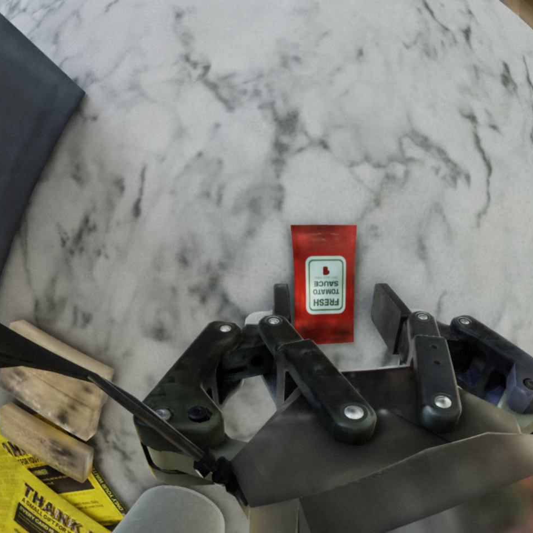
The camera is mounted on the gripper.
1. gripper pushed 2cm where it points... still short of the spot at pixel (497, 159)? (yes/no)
Yes
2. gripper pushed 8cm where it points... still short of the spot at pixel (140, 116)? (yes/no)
No
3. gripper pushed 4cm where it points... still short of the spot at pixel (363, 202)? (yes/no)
No
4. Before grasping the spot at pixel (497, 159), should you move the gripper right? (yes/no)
Yes
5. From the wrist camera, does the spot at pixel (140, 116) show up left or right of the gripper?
left
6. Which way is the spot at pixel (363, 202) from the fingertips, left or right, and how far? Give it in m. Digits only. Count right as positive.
0.020
